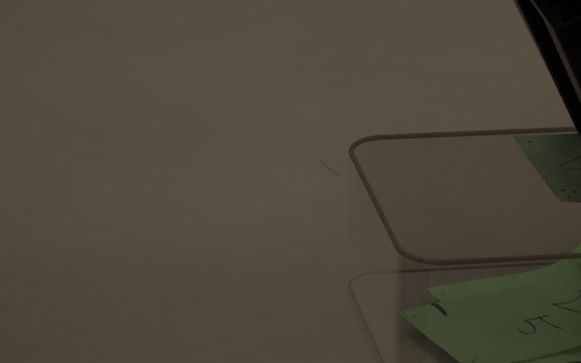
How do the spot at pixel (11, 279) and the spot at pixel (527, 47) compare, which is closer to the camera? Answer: the spot at pixel (11, 279)
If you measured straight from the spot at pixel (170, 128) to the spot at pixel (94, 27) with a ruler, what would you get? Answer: 0.109m
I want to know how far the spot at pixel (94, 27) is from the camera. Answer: 1.256m
